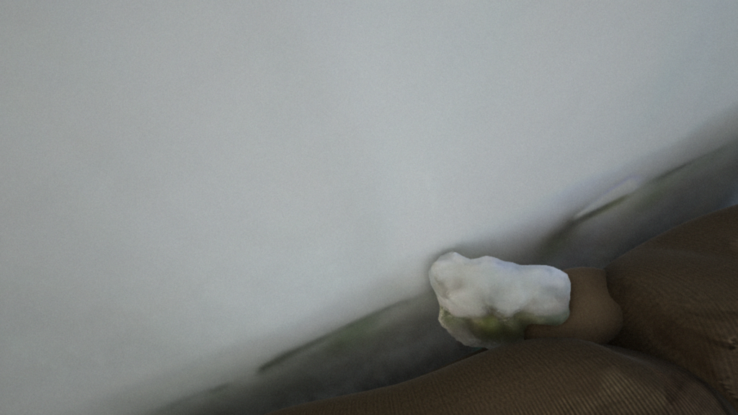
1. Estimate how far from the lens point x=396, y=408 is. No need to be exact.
10 inches or so.
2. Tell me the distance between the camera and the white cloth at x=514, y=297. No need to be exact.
Roughly 12 inches from the viewpoint.
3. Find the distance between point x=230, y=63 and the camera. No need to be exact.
8 inches, roughly.
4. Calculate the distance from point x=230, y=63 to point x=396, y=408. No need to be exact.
My estimate is 14 inches.
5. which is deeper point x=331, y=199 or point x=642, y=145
I'd go with point x=642, y=145.
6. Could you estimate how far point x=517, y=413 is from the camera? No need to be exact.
Depth: 9 inches.
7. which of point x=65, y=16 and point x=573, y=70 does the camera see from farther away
Probably point x=573, y=70.
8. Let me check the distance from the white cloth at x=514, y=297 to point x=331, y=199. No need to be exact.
Estimated: 9 inches.
